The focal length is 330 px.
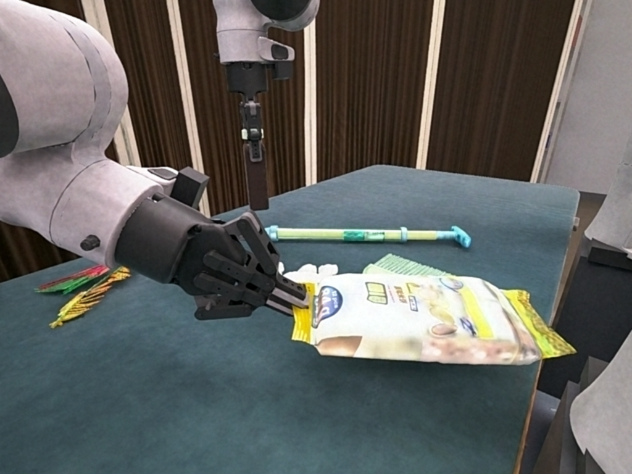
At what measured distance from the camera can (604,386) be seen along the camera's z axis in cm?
24.9

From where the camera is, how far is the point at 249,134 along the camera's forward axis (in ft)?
1.916

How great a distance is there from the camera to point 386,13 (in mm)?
1319

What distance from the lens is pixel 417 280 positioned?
0.330 meters

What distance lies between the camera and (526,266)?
21.90 inches

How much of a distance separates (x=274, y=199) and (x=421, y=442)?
0.760m

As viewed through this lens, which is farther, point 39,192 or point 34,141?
point 39,192

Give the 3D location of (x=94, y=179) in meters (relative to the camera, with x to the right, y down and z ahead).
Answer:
(-0.179, -0.047, 0.263)

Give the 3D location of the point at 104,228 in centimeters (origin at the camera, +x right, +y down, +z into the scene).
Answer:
(-16.7, -0.7, 25.8)

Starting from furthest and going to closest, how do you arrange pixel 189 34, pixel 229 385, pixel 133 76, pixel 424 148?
pixel 424 148 > pixel 189 34 > pixel 133 76 > pixel 229 385

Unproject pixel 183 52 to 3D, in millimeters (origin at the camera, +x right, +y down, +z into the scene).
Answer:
(-500, -696, 1230)

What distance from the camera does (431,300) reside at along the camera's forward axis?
0.975ft

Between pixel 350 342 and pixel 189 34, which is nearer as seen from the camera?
pixel 350 342

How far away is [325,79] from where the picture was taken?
140.6cm

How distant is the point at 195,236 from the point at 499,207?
81.4cm

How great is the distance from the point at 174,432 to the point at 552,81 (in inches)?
68.92

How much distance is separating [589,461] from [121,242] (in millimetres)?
393

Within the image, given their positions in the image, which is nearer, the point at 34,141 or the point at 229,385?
the point at 34,141

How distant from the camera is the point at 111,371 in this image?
0.353 metres

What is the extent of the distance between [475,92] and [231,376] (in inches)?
60.40

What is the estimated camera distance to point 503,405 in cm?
30.9

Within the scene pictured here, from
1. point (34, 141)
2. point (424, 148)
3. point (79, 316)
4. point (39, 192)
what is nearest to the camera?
point (34, 141)

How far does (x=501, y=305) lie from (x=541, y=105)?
1499mm
